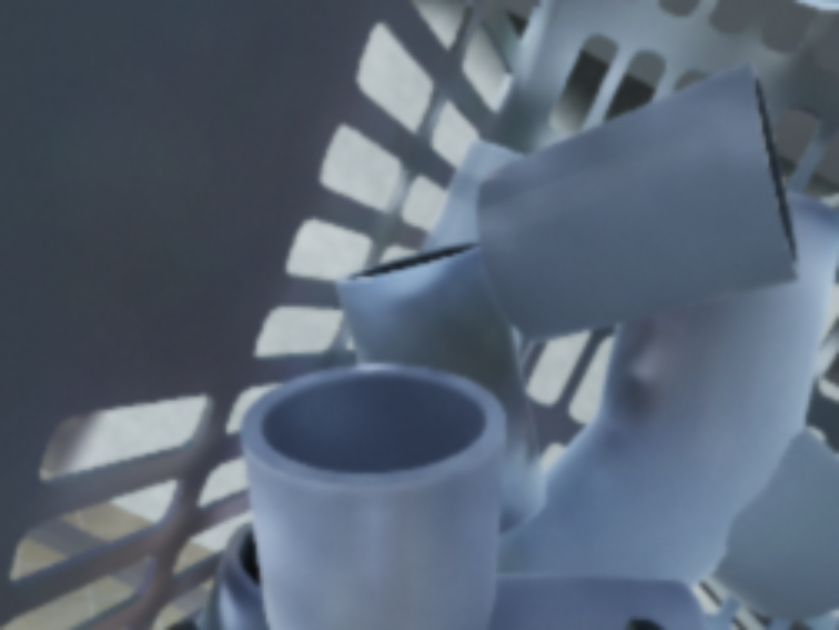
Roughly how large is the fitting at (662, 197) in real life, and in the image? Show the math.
Real size ~ 6.7 cm
Endpoints: (480, 244), (782, 168)
Apparent size = sqrt((782 - 480)**2 + (244 - 168)**2) = 311 px
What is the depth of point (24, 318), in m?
0.080
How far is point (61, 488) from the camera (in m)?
0.100
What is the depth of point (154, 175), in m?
0.087
